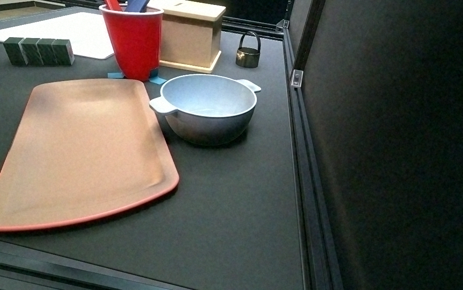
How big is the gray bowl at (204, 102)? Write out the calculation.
Real size ≈ 11.9 cm
Opposite edges: (149, 101), (251, 116)
Size in pixels = √((251 − 149)² + (116 − 101)²) = 103 px
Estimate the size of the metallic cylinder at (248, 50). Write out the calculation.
Real size ≈ 7.8 cm
Opposite edges: (246, 67), (252, 31)
Size in pixels = √((252 − 246)² + (67 − 31)²) = 36 px
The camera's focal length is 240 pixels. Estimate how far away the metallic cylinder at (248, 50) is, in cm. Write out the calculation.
Depth = focal length × real size / size in pixels = 240 × 7.8 / 36 = 52.0 cm
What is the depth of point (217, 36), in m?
0.524
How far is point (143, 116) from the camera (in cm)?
31.7
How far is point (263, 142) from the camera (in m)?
0.322
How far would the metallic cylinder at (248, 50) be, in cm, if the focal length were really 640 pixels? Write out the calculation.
Depth = focal length × real size / size in pixels = 640 × 7.8 / 36 = 138.7 cm
